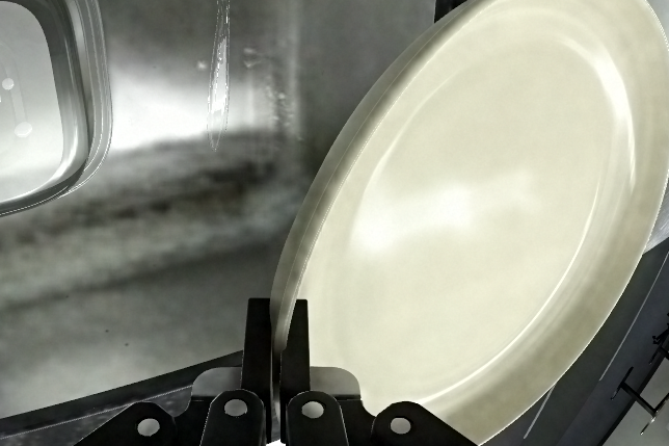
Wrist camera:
Input: do i go right to grab the fork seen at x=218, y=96?
Output: No.
Input: Up-down offset from the TCP line to the clear plastic container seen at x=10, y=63, per the wrist camera? Roughly is fine. Use a full sentence.
Output: To line the gripper up with the clear plastic container in its own frame, it must move 7 cm up.
Input: The clear plastic container: left or right of the hand? Use a full sentence.
Output: Measured against the claw, the clear plastic container lies left.
Input: How far ahead along the tool axis is the clear plastic container from the TCP? Roughly is fine. Use a full sentence.
Output: The approach-axis offset between the TCP and the clear plastic container is 11 cm.
Input: gripper cam: up or down to line up with the fork? Use a full sentence.
Output: Seen from the hand camera, aiming at the fork calls for a shift up.
Input: find the forward offset of the fork from the fingertips along the gripper's pointing direction
Roughly is fine. Use a full sentence.
Output: Ignoring sideways offset, the fork is ahead of the fingertips along the gripper's axis by 20 cm.
